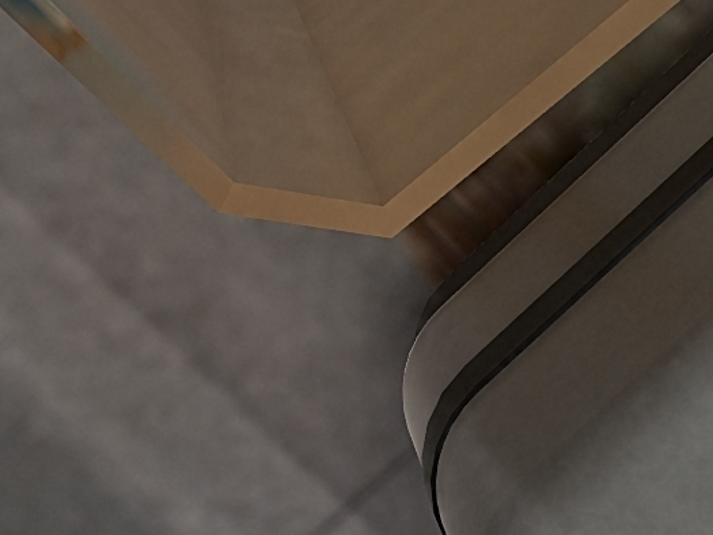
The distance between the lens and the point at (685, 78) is eighty-seven centimetres.
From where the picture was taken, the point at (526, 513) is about sixty-seven centimetres away.
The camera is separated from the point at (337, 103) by fifty-seven centimetres.
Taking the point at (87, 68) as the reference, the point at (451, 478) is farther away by twenty-eight centimetres.
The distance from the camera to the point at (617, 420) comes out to sixty-seven centimetres.
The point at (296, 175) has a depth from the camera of forty-nine centimetres.
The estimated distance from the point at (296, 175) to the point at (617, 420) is twenty-two centimetres.
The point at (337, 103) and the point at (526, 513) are seventeen centimetres apart.
